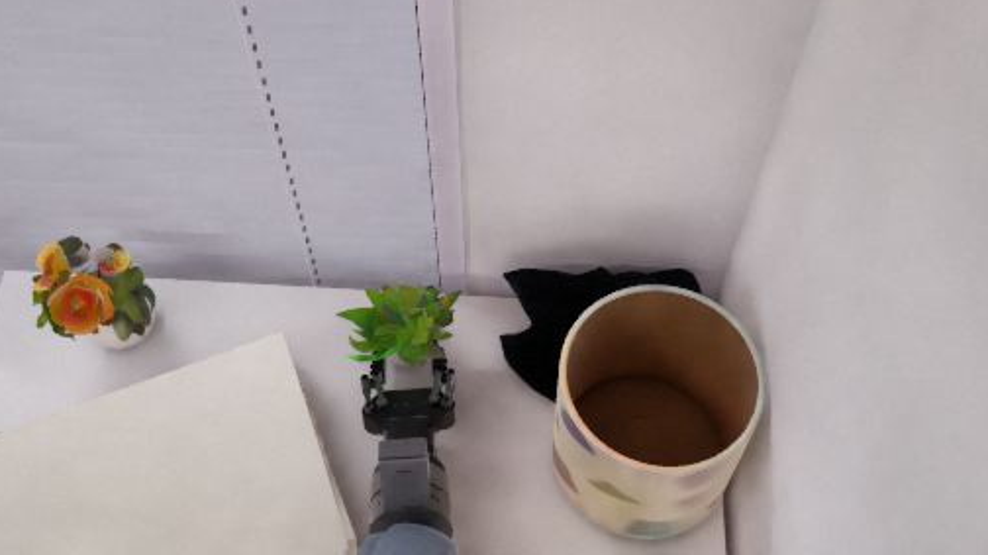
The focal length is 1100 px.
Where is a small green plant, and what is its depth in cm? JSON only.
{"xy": [391, 326], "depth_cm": 111.0}
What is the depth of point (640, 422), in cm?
114.0
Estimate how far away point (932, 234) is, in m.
0.594
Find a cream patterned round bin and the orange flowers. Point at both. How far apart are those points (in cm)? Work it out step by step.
Cream patterned round bin: pixel (687, 403), depth ≈ 115.0 cm
Orange flowers: pixel (67, 304), depth ≈ 111.1 cm
Difference in the image plane ≈ 64.4 cm
Depth difference = 115.0 - 111.1 = 3.9 cm
Straight-line distance = sqrt(difference in the image plane^2 + depth difference^2) = sqrt(64.4^2 + 3.9^2) = 64.5 cm
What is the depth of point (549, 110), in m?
0.971
